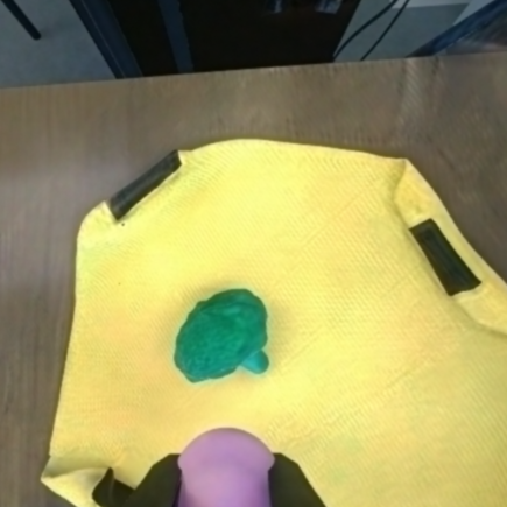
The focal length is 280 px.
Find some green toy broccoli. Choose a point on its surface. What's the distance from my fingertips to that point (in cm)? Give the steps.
Where the fingertips would meet: pixel (227, 485), depth ~ 10.9 cm
Green toy broccoli: pixel (219, 324), depth ~ 13.0 cm
Forward = object depth - fingertip depth = 13.0 - 10.9 = 2.1 cm
Right of the fingertips ~ -0.5 cm
Down from the fingertips ~ -5.8 cm
Straight-line distance = sqrt(forward**2 + right**2 + down**2) = sqrt(2.1**2 + (-0.5)**2 + (-5.8)**2) = 6.2 cm
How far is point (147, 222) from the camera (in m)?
0.18
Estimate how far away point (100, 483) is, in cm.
15.0
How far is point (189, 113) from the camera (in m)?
0.20
